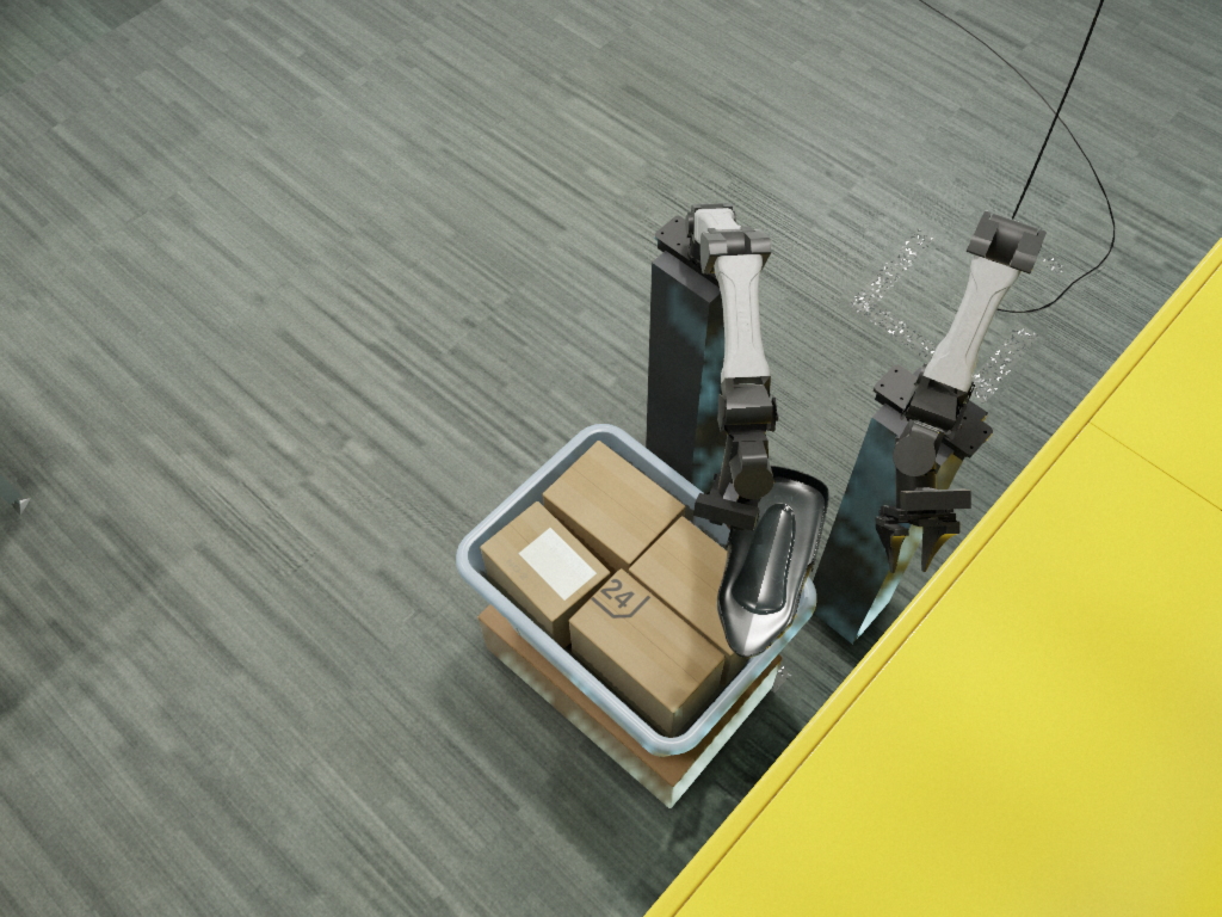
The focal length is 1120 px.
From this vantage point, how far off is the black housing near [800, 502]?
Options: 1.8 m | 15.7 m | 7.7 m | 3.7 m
1.8 m
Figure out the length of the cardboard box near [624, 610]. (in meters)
0.3 m
